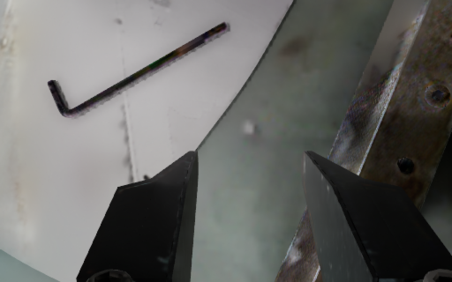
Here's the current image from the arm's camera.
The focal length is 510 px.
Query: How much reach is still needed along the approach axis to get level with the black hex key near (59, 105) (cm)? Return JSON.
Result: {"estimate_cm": 17.1}
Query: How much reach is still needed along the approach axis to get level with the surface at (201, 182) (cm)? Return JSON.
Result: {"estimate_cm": 13.7}
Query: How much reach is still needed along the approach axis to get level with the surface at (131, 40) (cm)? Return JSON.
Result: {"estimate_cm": 19.0}
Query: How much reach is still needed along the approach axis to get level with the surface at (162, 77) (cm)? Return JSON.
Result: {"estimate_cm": 17.3}
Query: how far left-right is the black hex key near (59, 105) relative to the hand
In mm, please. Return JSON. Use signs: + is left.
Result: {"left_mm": 103}
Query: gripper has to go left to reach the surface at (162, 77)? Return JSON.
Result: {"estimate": true}
